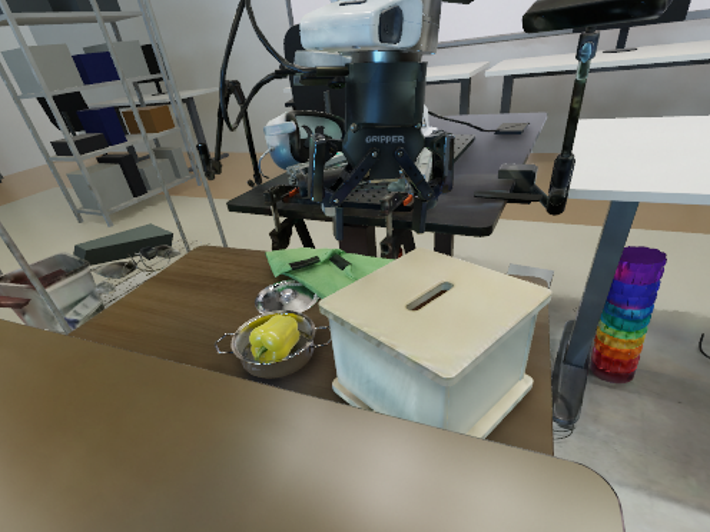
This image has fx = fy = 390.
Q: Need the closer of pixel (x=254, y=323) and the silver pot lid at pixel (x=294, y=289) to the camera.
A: Pixel (x=254, y=323).
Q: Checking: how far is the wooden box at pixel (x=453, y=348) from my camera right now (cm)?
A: 28.3cm.
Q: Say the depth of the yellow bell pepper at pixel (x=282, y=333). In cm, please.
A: 43.3cm.
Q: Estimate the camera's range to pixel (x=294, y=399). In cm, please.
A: 23.1cm.
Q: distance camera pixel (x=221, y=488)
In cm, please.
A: 18.3cm.
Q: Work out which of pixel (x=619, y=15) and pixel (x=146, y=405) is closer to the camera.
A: Pixel (x=146, y=405).
